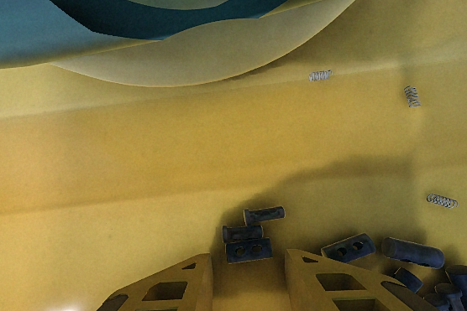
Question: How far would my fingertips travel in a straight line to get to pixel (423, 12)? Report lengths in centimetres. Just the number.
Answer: 14.3

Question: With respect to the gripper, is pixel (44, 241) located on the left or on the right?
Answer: left

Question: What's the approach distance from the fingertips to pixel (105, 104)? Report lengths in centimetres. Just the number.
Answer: 4.1

